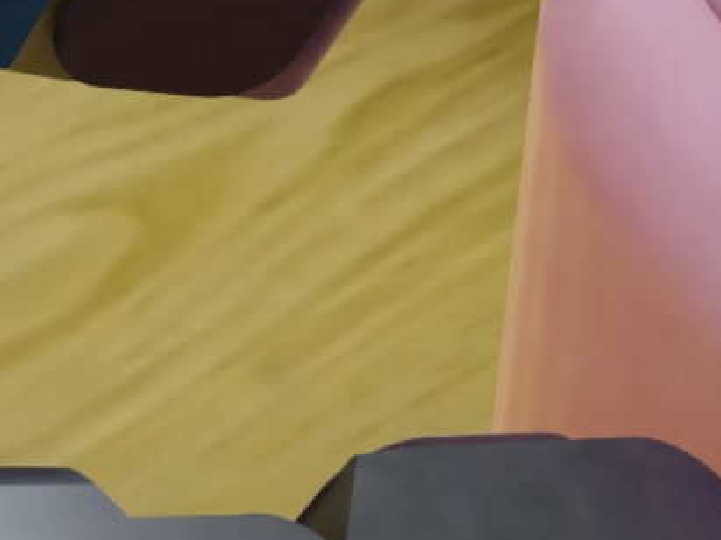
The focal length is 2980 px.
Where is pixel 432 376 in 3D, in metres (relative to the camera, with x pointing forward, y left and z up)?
(0.543, -0.013, -0.019)

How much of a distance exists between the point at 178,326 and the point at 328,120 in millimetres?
66

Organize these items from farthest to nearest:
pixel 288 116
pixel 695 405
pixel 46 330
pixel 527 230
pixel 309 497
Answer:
pixel 288 116
pixel 46 330
pixel 309 497
pixel 527 230
pixel 695 405

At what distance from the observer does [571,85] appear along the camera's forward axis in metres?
0.348

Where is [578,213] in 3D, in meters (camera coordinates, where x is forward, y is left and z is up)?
(0.347, -0.025, 0.007)

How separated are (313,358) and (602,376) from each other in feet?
0.660

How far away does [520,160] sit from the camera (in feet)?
1.928

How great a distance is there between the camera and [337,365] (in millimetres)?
546

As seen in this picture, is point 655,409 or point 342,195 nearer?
point 655,409

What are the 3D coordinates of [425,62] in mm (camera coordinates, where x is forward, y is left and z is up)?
(612, -13, 43)

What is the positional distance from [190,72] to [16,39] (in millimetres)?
22

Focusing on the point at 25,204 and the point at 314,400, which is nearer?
the point at 314,400

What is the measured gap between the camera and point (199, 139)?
0.596 m

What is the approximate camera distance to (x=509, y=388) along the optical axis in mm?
389

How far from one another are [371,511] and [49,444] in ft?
0.859

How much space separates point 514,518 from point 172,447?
0.819ft

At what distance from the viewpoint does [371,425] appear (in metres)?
0.534

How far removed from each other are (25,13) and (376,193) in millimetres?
249

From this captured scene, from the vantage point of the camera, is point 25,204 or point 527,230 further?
point 25,204

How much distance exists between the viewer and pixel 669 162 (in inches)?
12.95

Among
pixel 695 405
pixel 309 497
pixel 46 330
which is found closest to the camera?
pixel 695 405

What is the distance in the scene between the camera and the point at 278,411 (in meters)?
0.538

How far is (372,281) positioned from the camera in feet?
1.847
